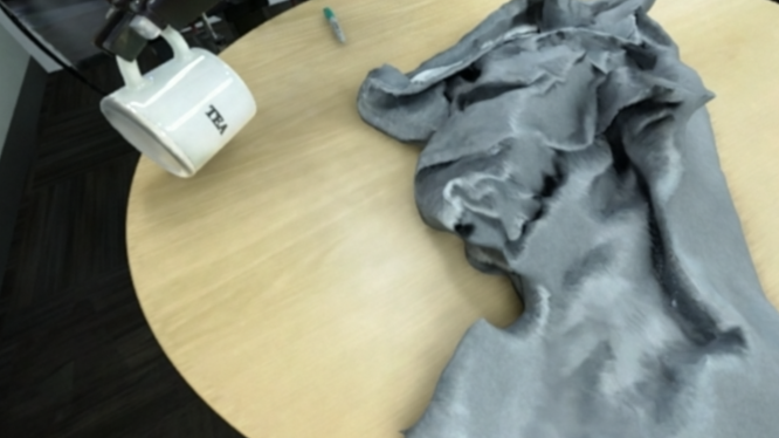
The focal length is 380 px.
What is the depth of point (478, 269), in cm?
32.4
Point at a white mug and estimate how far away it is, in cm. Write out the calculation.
Pixel: (201, 104)
Edges: (129, 141), (215, 56)
Size in the image = √((215 - 129)² + (141 - 56)²) = 121 px
Physical size ≈ 12.6 cm
Depth = focal length · physical size / size in the image = 380 · 12.6 / 121 = 39.6 cm
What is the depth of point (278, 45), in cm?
63.1
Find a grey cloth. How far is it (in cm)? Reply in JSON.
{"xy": [567, 176], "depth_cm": 31.8}
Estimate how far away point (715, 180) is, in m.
0.335
